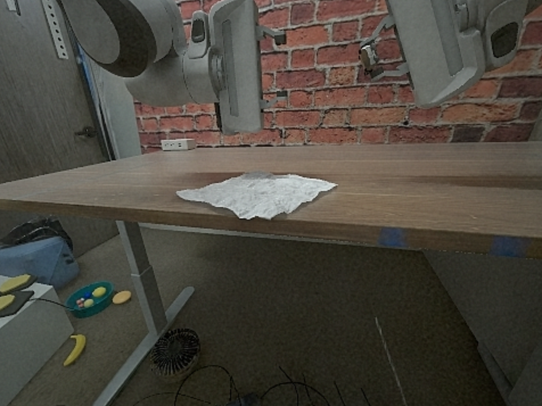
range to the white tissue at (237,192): 37.0 cm.
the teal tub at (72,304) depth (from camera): 126.4 cm.
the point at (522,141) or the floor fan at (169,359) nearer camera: The point at (522,141).
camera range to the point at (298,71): 88.3 cm.
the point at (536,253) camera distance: 22.9 cm.
